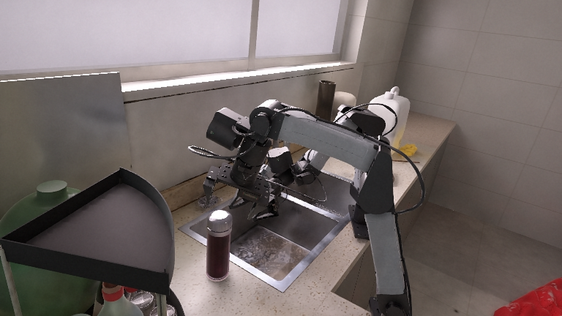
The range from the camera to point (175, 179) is 1.12 m.
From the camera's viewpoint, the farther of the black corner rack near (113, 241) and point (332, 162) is point (332, 162).
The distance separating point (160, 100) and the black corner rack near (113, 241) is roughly 0.53 m.
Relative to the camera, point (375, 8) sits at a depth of 2.07 m.
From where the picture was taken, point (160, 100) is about 0.98 m away.
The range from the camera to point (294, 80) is 1.55 m.
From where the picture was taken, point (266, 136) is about 0.63 m away.
